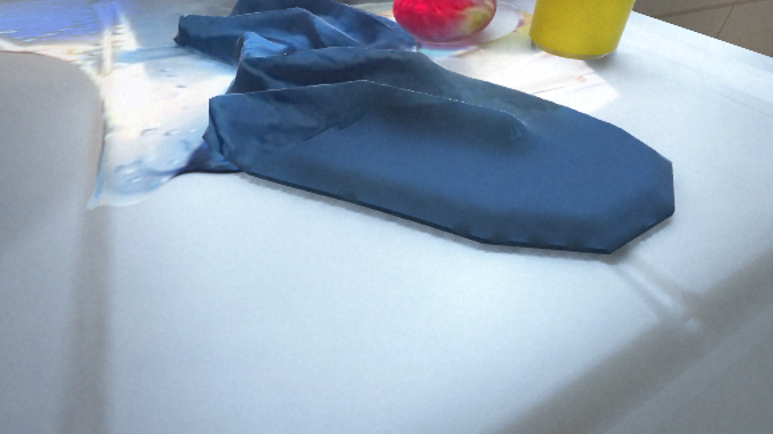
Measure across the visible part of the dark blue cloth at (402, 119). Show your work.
True size ≈ 17.4 cm
Endpoints: (236, 71), (674, 199)
Size in pixels = √((674 − 236)² + (199 − 71)²) = 456 px
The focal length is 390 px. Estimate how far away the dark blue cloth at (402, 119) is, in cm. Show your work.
Distance = focal length × true size / size in pixels = 390 × 17.4 / 456 = 14.9 cm
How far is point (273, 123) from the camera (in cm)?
14.2
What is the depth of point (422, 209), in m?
0.121
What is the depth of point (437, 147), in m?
0.140
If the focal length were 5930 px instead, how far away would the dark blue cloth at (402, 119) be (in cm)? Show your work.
Distance = focal length × true size / size in pixels = 5930 × 17.4 / 456 = 226.3 cm
